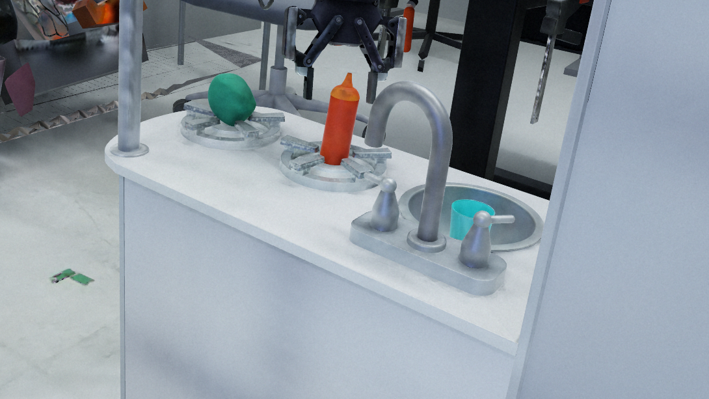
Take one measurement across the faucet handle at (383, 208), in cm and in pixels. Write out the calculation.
Real span: about 5.4 cm
Opposite edges: (379, 177), (387, 231)
Span in pixels = sqrt((387 - 379)^2 + (231 - 177)^2) = 55 px
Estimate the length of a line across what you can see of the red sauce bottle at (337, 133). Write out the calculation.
Real span: about 8.2 cm
Opposite edges: (332, 165), (344, 100)
Span in pixels = sqrt((344 - 332)^2 + (165 - 100)^2) = 66 px
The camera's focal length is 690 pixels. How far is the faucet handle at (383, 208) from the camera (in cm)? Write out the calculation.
Depth = focal length * real span / span in pixels = 690 * 5.4 / 55 = 67.7 cm
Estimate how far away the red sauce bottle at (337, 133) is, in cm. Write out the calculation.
Depth = focal length * real span / span in pixels = 690 * 8.2 / 66 = 85.7 cm
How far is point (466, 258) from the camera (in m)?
0.634
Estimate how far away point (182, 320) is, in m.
0.804
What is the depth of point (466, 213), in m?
0.797
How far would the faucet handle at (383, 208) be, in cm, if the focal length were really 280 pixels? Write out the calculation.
Depth = focal length * real span / span in pixels = 280 * 5.4 / 55 = 27.5 cm
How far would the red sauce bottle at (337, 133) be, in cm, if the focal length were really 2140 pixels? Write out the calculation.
Depth = focal length * real span / span in pixels = 2140 * 8.2 / 66 = 265.9 cm
